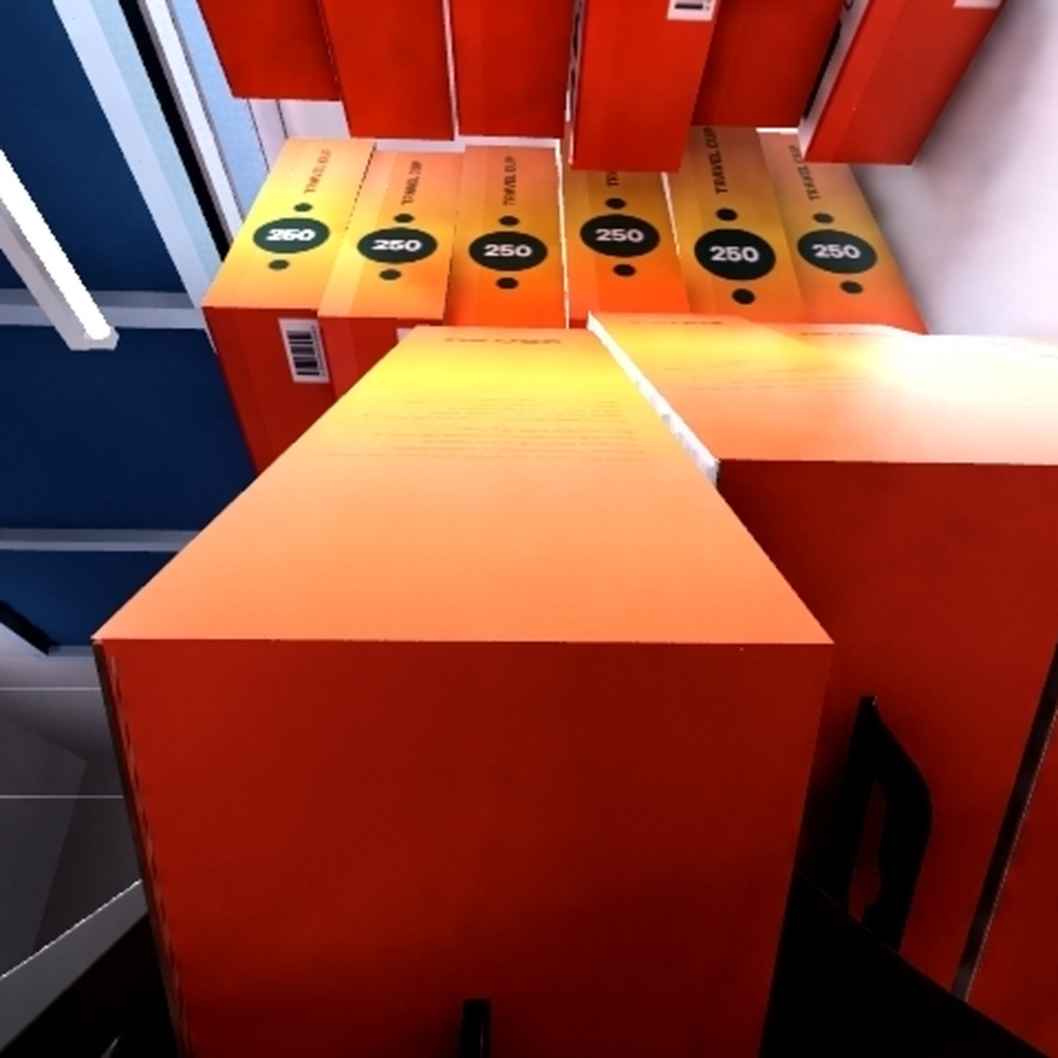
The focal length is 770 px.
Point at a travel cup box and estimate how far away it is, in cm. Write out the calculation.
Location: (865, 95)
Edge pixels: (831, 38), (945, 105)
Apparent size = √((945 − 831)² + (105 − 38)²) = 132 px
Physical size ≈ 6.0 cm
Depth = focal length × physical size ÷ apparent size = 770 × 6.0 ÷ 132 = 35.0 cm
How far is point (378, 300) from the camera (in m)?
0.351
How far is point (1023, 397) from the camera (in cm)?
15.7
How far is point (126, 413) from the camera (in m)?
1.409
